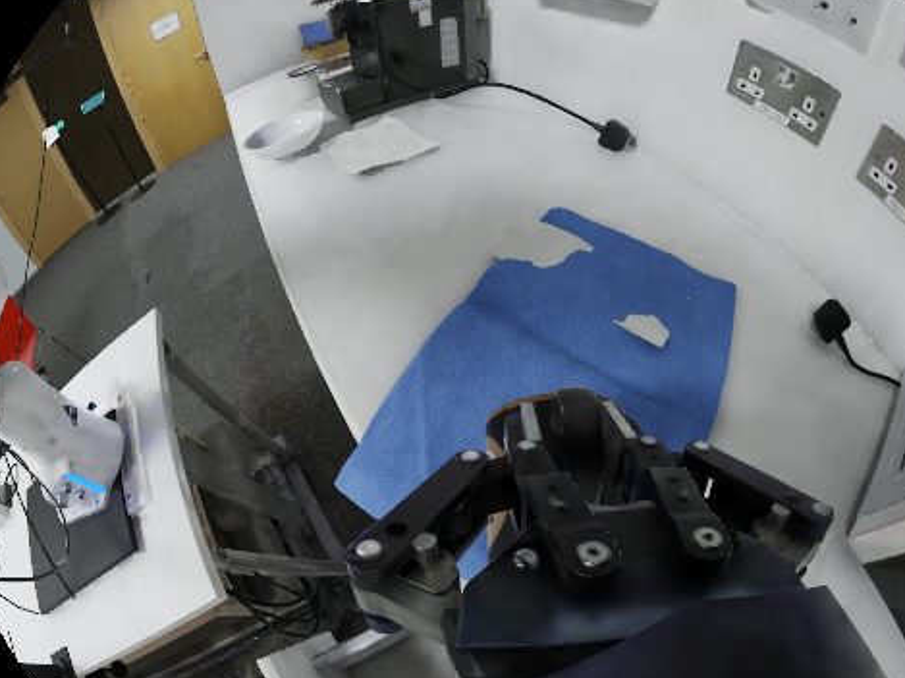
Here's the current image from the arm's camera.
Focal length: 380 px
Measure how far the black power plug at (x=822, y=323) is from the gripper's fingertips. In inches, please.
15.2 inches
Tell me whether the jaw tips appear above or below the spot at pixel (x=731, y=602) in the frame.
above
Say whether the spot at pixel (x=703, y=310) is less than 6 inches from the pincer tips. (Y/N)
N
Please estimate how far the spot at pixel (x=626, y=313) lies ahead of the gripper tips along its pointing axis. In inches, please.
7.5 inches
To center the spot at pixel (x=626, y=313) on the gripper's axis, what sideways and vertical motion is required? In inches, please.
3.6 inches to the right, 0.7 inches up
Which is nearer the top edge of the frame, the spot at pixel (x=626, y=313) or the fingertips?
the spot at pixel (x=626, y=313)
